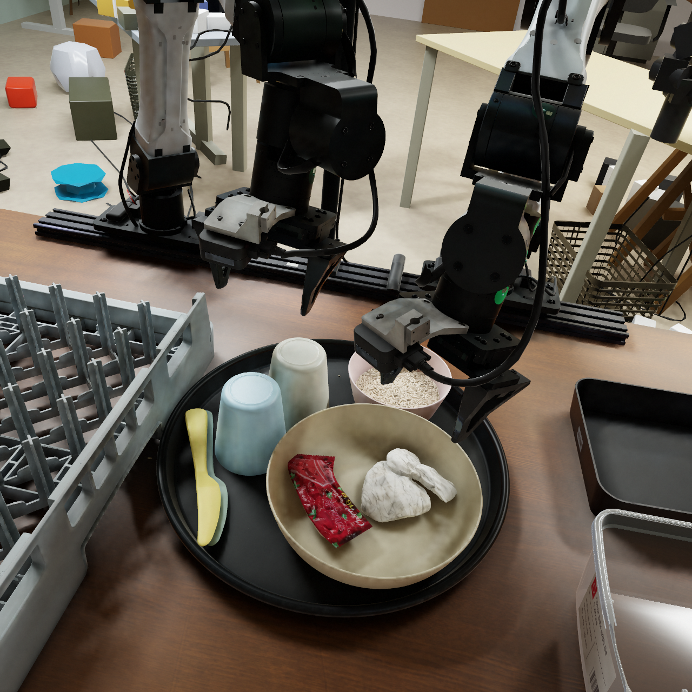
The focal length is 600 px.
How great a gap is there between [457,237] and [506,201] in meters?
0.039

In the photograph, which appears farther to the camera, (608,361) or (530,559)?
(608,361)

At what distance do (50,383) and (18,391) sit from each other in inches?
2.31

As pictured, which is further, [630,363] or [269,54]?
[630,363]

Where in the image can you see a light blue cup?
[249,430]

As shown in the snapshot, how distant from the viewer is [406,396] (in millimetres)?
695

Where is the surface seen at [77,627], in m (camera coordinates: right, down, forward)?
(-0.216, 0.227, 0.485)

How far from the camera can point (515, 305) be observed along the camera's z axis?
85.0cm

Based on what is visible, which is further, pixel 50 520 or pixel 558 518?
pixel 558 518

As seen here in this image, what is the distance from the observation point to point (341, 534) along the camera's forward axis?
0.543 metres

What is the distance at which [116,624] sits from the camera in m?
0.490

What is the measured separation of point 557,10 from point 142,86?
0.507 metres

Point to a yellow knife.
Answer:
(205, 534)

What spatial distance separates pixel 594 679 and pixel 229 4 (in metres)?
0.612

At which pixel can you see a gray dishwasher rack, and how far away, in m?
(28,558), 0.510 m

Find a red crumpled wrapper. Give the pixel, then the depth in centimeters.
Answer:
(341, 518), 55.5 centimeters

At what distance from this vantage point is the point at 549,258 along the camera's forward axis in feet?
7.671

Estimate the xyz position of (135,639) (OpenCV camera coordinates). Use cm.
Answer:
(-16.8, 23.5, 48.3)

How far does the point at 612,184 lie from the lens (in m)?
1.845

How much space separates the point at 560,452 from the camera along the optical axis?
68.8 centimetres

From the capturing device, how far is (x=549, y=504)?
2.064ft
